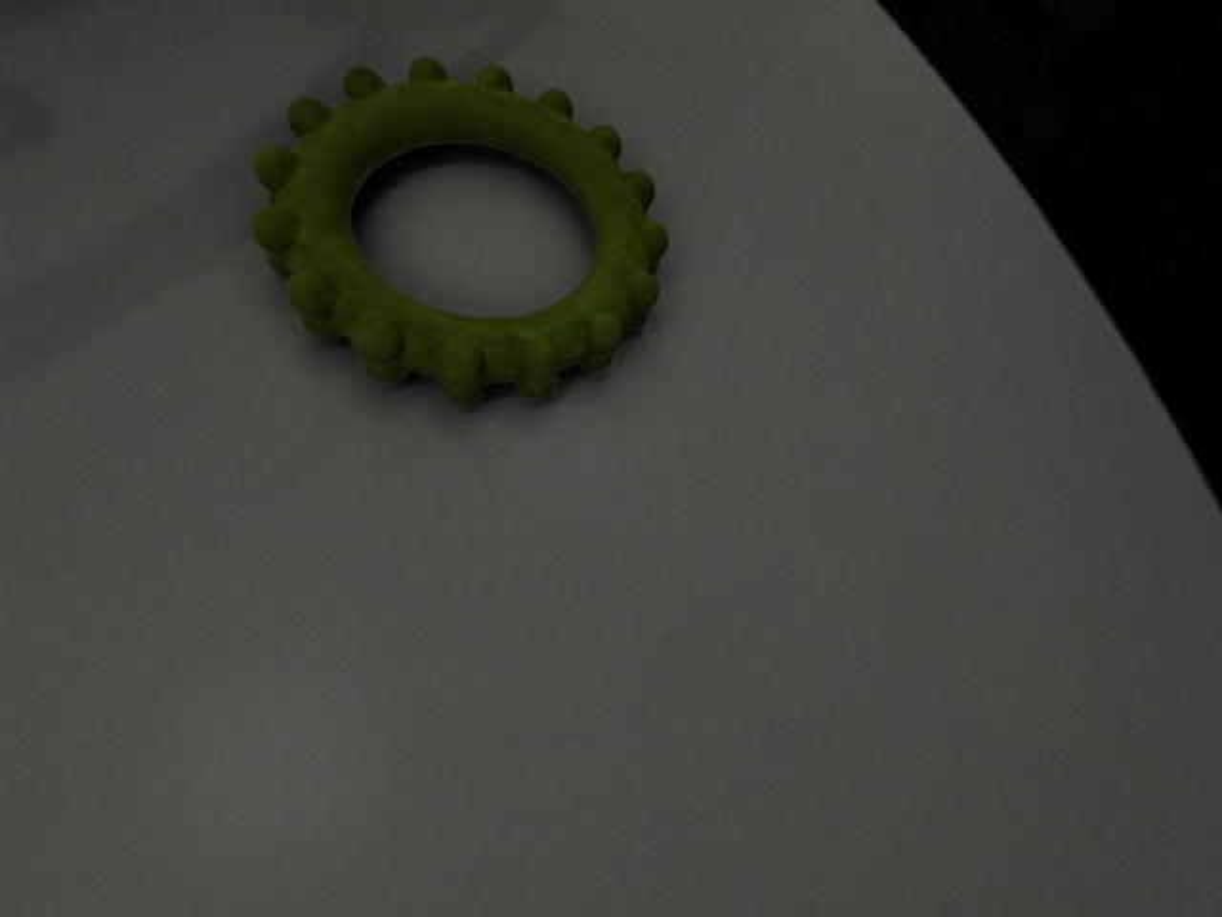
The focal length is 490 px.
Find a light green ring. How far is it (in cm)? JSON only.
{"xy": [335, 308], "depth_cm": 7.2}
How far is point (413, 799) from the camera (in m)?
0.06
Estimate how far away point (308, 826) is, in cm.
6.0
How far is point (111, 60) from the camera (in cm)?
8.8
